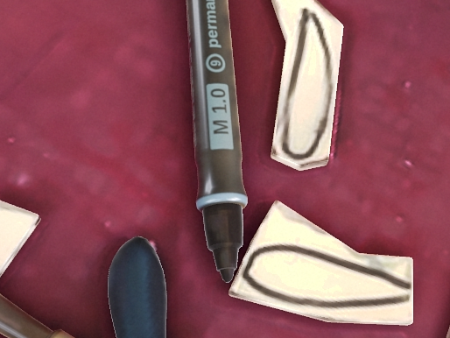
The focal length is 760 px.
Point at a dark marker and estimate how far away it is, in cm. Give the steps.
Position in the image: (221, 207)
Endpoints: (191, 93), (236, 91)
Size in the image = √((236 − 191)² + (93 − 91)²) = 45 px
Real size ≈ 1.4 cm
Distance from the camera = focal length × real size ÷ size in the image = 760 × 1.4 ÷ 45 = 23.6 cm
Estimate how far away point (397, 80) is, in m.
0.265
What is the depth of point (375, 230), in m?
0.242
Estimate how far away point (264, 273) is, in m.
0.227
